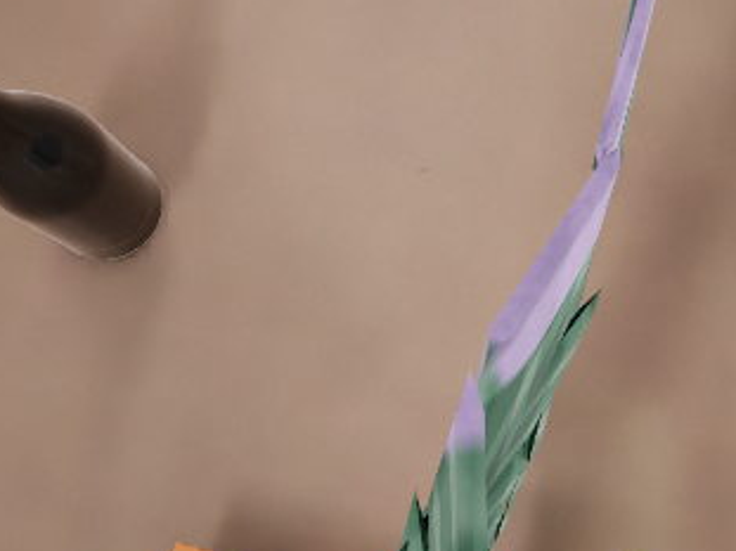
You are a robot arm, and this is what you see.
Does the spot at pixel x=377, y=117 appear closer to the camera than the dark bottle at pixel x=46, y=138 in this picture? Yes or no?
no
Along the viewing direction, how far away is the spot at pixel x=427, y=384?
0.772 metres
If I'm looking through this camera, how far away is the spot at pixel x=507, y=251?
0.786 metres
